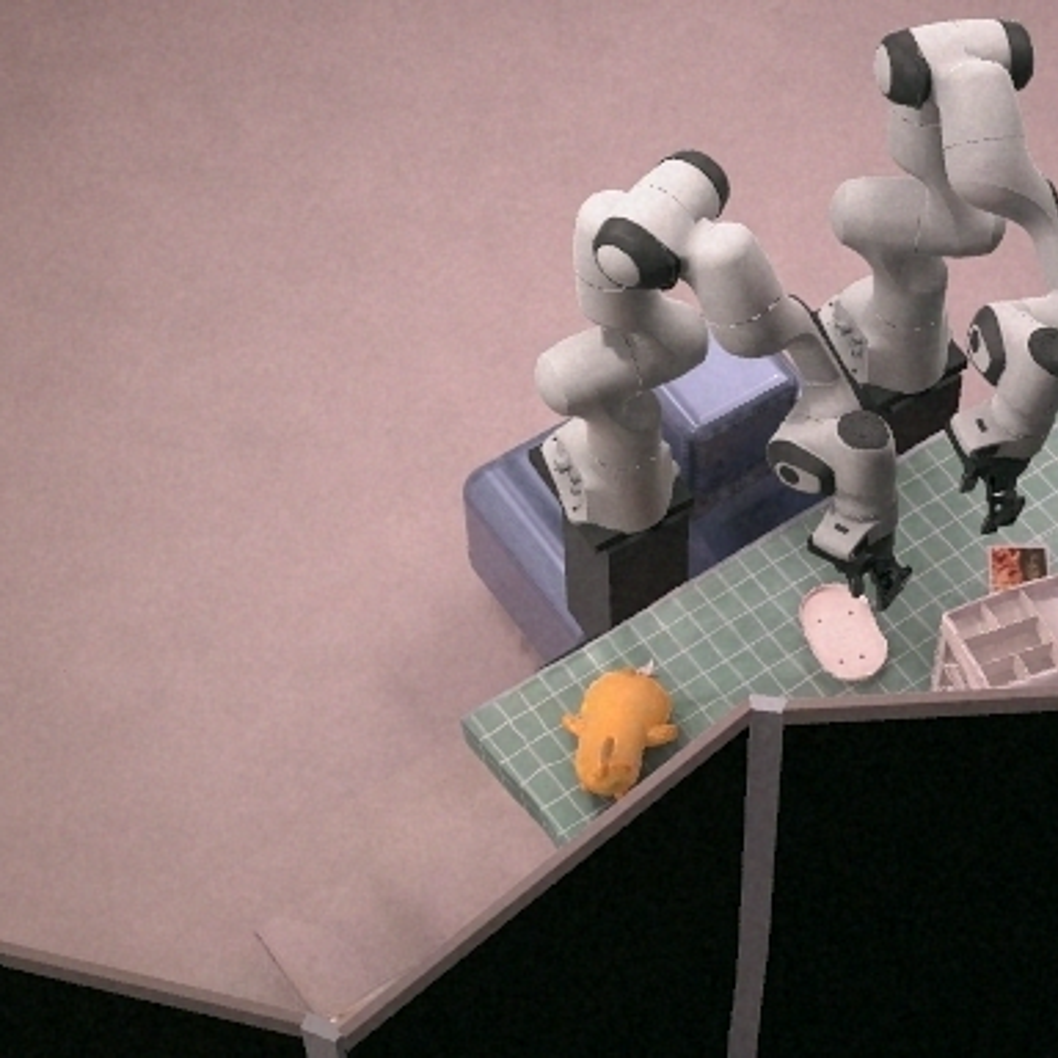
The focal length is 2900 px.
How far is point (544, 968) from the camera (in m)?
3.03
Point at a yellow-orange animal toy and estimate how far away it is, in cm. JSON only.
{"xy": [632, 717], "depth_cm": 403.0}
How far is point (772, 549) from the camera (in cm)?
431.0
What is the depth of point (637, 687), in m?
4.04
